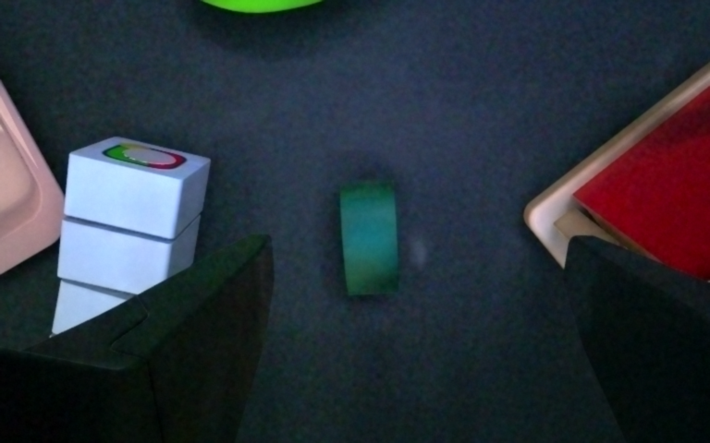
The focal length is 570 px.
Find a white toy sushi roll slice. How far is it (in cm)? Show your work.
Location: (105, 192)
Endpoints: (67, 170), (204, 201)
Span in the image = √((204 - 67)² + (201 - 170)²) = 140 px
Actual span ≈ 4.8 cm
Depth = focal length × actual span / span in the image = 570 × 4.8 / 140 = 19.5 cm
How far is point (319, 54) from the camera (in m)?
0.21
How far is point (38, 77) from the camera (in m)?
0.21
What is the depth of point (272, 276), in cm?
11.1
